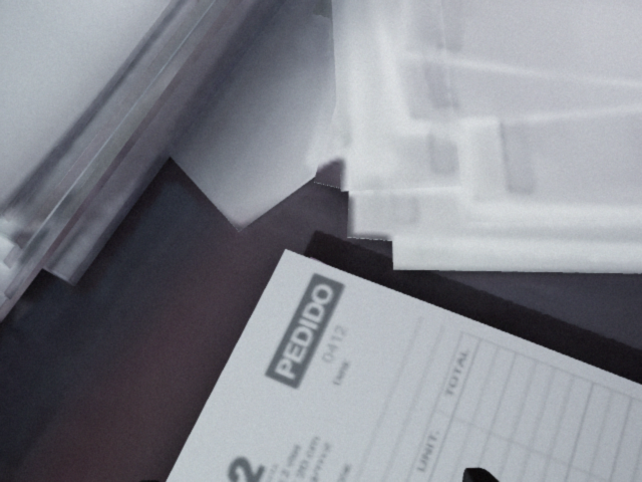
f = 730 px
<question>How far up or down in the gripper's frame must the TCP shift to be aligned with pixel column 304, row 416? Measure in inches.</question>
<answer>The gripper's vertical error to pixel column 304, row 416, expressed in its own frame, is 2.0 in down.</answer>
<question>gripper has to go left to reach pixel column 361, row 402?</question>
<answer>No</answer>
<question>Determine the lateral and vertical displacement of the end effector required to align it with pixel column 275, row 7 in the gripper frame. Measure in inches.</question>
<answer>The gripper should go 0.6 in left and 1.9 in up.</answer>
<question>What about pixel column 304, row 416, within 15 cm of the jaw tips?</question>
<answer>Yes</answer>
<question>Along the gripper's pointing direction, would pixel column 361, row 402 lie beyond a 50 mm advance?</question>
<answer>Yes</answer>
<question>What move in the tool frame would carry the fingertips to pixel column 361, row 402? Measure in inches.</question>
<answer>In the end effector's own frame, reaching pixel column 361, row 402 takes a move of 0.5 in right, 1.9 in down and 3.5 in forward.</answer>
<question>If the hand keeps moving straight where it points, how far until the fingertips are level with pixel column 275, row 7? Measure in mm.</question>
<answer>208 mm from the fingertips.</answer>
